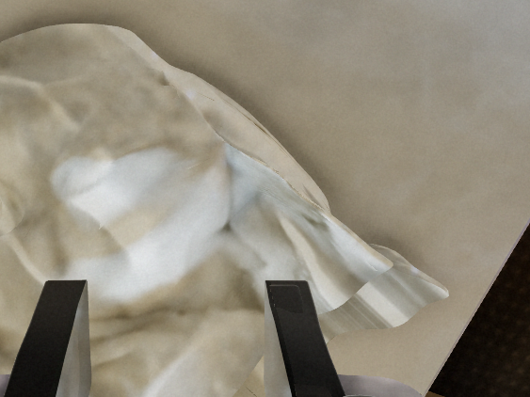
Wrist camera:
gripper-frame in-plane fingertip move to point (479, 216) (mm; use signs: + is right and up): (134, -48)
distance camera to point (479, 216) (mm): 320
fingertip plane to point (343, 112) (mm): 184
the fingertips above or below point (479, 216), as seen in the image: below
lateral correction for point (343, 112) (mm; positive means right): 70
